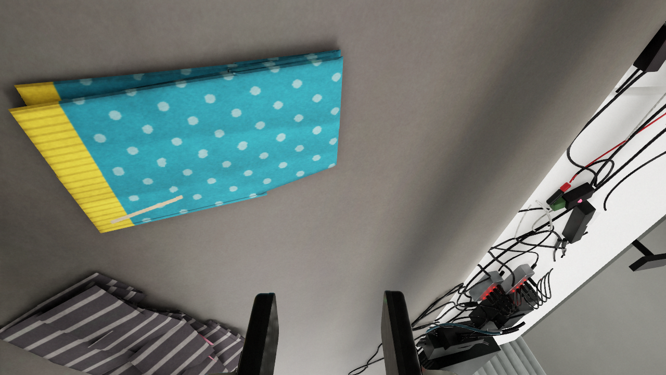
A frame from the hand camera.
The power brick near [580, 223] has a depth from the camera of 770 millimetres.
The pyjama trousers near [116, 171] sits 325 millimetres from the camera.
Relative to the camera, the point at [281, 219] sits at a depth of 476 millimetres.
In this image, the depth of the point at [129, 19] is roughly 263 millimetres.
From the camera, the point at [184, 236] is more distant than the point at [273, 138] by 85 millimetres.
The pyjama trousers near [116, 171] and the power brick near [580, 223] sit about 828 millimetres from each other.
